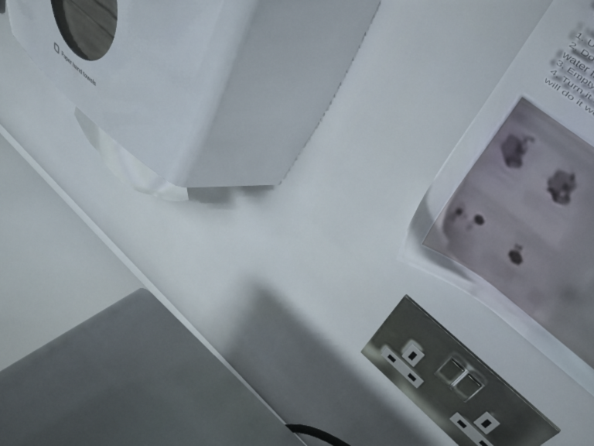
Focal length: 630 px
[request] Compute the depth of the spot at pixel <234, 355> in camera coordinates. (in meters)
[reply] 0.672 metres
[request] What's the distance to the spot at pixel <181, 197> from the camera position in meters?
[reply] 0.503 metres
[request] Find the difference in distance from the camera, the spot at pixel <544, 431> versus the spot at pixel <203, 17>. (in meters)
[reply] 0.109 metres
[request] What's the camera depth reading for the spot at pixel <305, 252> in meters?
[reply] 0.549 metres
